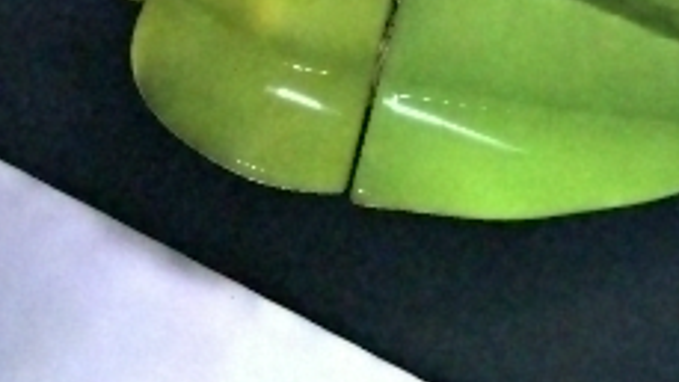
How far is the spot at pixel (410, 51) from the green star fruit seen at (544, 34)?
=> 16 mm
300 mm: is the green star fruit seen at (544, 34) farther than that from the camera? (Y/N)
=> Y
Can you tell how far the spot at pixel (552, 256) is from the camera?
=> 638 mm
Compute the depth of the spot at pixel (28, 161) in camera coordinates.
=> 641 mm
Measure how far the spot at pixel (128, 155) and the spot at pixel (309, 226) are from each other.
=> 24 mm
